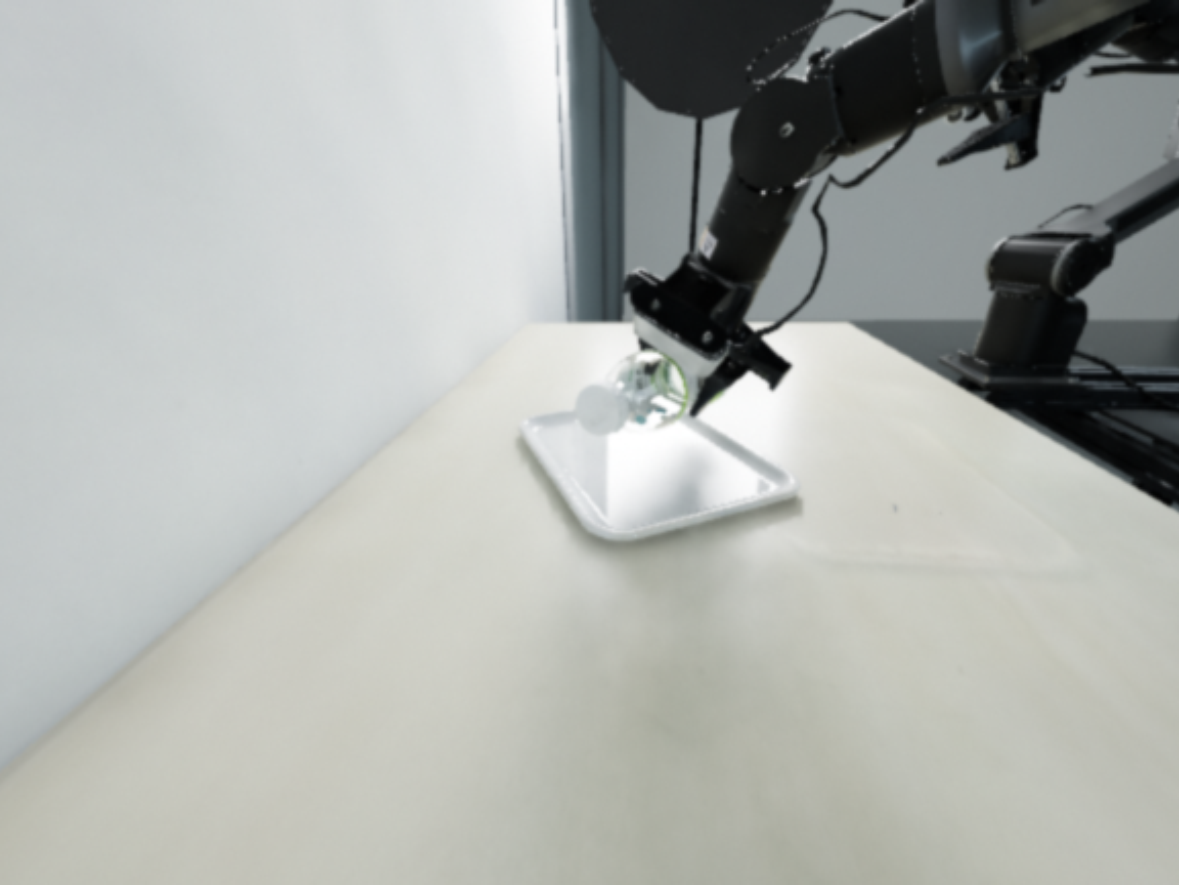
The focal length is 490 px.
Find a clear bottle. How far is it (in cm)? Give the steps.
Pixel: (656, 390)
Opposite edges: (640, 352), (670, 425)
Apparent span = sqrt((670 - 640)^2 + (425 - 352)^2) = 79 px
Physical span: about 6.6 cm
Distance from the camera = focal length * physical span / apparent span = 490 * 6.6 / 79 = 40.9 cm
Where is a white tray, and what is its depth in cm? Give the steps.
Pixel: (717, 484)
Opposite edges: (548, 473), (797, 477)
Apparent span = sqrt((797 - 548)^2 + (477 - 473)^2) = 249 px
Physical span: about 21.7 cm
Distance from the camera = focal length * physical span / apparent span = 490 * 21.7 / 249 = 42.7 cm
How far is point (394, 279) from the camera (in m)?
0.55
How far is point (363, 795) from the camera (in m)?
0.21
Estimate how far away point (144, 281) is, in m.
0.28
